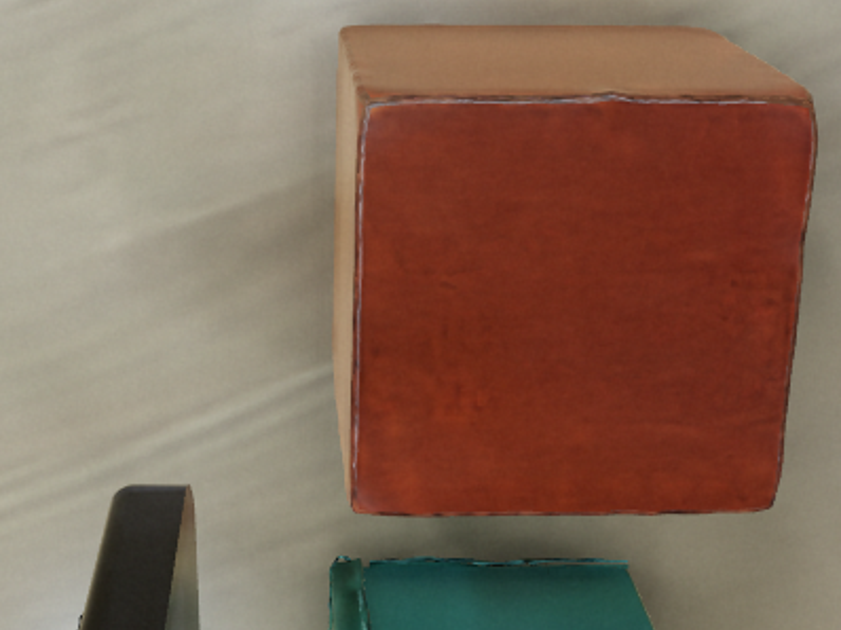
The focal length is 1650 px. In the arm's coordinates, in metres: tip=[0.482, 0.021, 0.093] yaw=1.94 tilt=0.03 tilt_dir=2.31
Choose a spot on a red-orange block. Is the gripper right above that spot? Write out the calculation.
Red-orange block: at (656, 237)
Spot straight below the gripper: (584, 415)
Error right in the image ≈ 0.007 m
Error up in the image ≈ 0.021 m
Image right, in the arm's axes = (cos(yaw), sin(yaw)) = (cos(1.94), sin(1.94)) = (-0.361, 0.933)
Image up, in the arm's axes = (-sin(yaw), cos(yaw)) = (-0.933, -0.361)
Move = error right × image right + error up × image up = 0.007 × (-0.361, 0.933) + 0.021 × (-0.933, -0.361) = (-0.022, -0.001) m
New position = tip + move = (0.482, 0.021) + (-0.022, -0.001) = (0.460, 0.020) m
Distance to move = √((-0.022)² + (-0.001)²) = 0.022 m
Lined up (within 0.02 m)? 0.022 ≥ 0.02, so no
